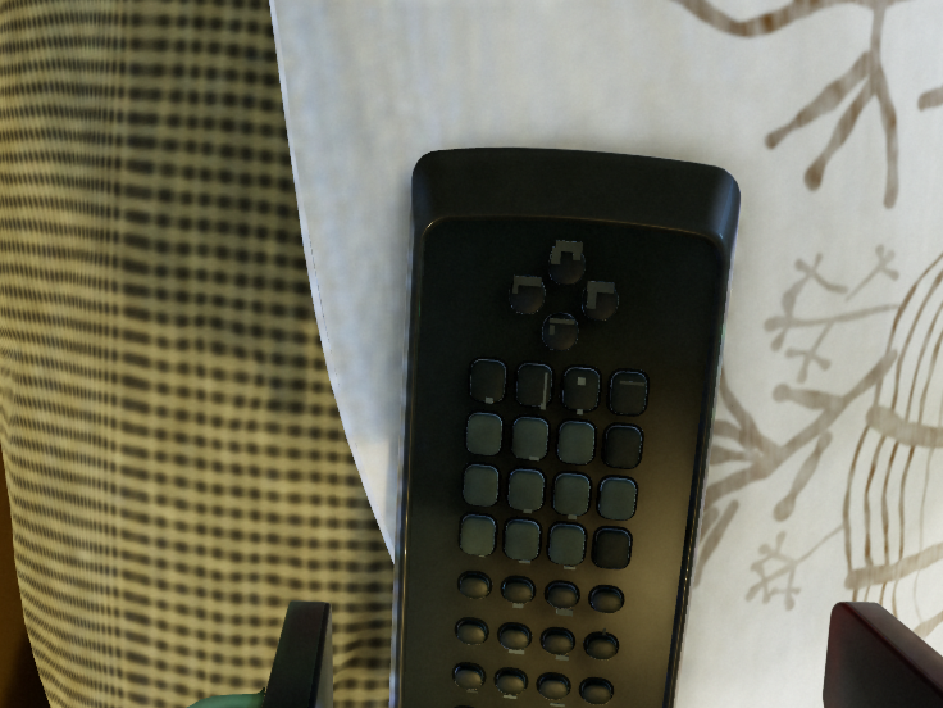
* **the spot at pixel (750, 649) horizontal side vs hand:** right
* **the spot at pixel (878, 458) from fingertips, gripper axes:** right: 0.06 m; up: 0.02 m; forward: 0.02 m
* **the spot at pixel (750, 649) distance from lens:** 0.18 m
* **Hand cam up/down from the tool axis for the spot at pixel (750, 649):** down
